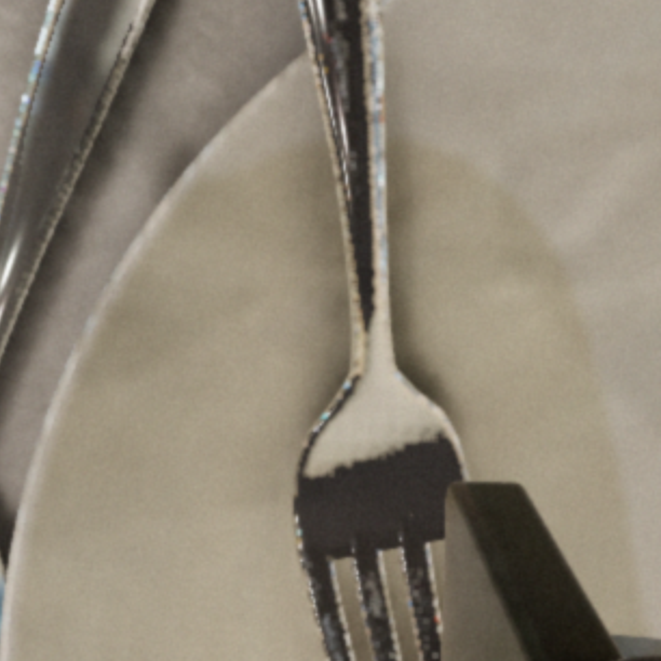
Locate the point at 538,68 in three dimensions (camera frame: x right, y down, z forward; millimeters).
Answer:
(29, -37, 194)

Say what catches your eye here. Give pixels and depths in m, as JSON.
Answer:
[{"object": "fork", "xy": [396, 480], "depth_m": 0.206}]

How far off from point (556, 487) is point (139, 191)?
0.077 m

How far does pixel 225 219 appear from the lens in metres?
0.185

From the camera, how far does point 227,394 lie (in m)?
0.197

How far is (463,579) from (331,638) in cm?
8.3

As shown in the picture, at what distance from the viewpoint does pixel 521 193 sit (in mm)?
203

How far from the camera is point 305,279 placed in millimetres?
197

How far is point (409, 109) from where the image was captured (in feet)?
0.625

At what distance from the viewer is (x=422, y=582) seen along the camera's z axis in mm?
207

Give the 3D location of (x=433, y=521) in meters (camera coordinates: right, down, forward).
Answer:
(0.015, 0.028, 0.208)

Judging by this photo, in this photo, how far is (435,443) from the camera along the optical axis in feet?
0.671

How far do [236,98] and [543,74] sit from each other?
1.86 inches

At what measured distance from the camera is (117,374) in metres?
0.185
